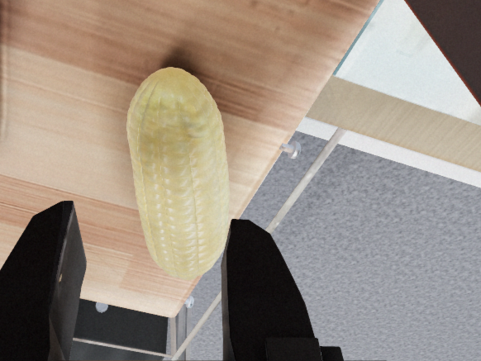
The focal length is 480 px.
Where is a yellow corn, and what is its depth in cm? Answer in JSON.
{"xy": [178, 163], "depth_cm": 14.3}
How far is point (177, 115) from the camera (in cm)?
13.6
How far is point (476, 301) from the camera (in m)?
1.199
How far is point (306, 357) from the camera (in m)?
0.094
